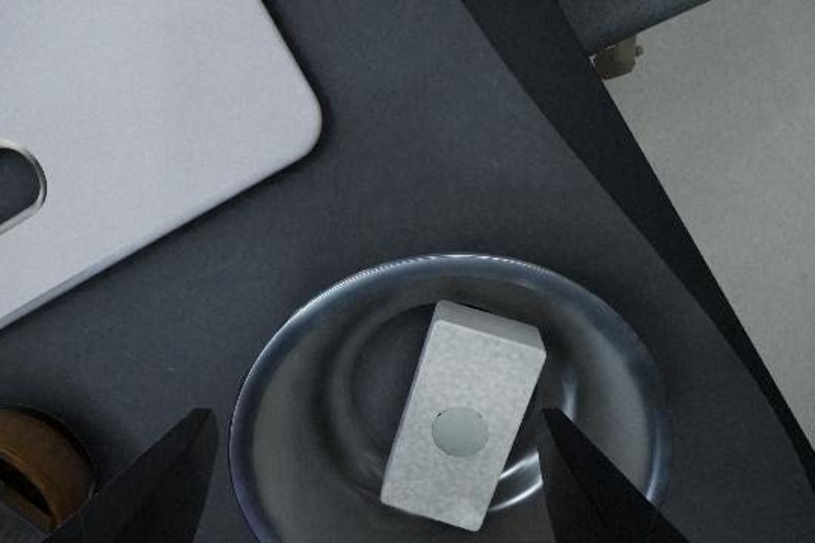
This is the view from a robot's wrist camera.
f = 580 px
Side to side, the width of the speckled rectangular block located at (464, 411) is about 3.6 cm.
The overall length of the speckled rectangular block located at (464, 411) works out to 7.3 cm.
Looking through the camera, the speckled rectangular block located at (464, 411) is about 18.4 cm away.
